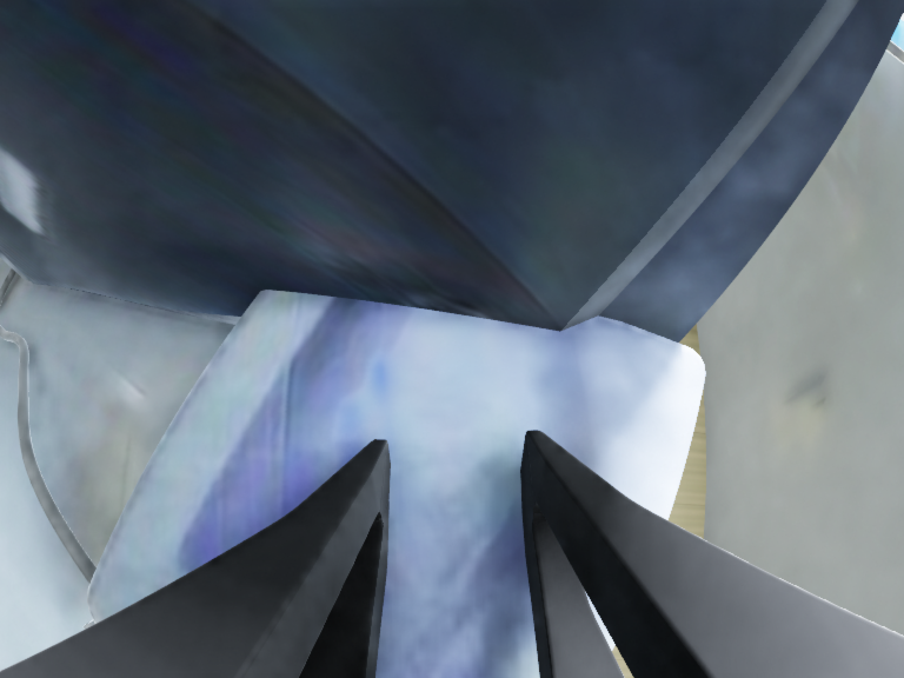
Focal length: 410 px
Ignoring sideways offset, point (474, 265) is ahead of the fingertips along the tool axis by 19 mm.
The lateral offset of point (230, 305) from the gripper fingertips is 69 mm to the left.
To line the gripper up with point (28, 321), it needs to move 247 mm to the left.
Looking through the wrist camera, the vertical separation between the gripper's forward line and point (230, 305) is 18 mm up.
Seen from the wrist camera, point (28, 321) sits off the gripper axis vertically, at 4 mm up.
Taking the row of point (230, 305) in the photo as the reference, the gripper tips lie below it.
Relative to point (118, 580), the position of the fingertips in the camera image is higher.
